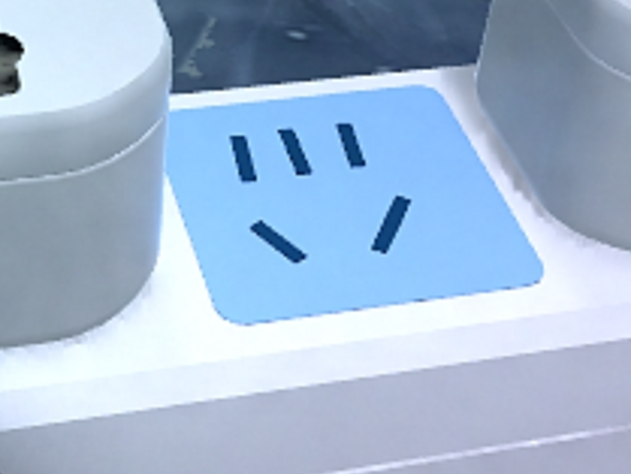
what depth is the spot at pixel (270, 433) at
16.5 cm
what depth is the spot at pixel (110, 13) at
15.0 cm
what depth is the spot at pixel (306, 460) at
17.0 cm
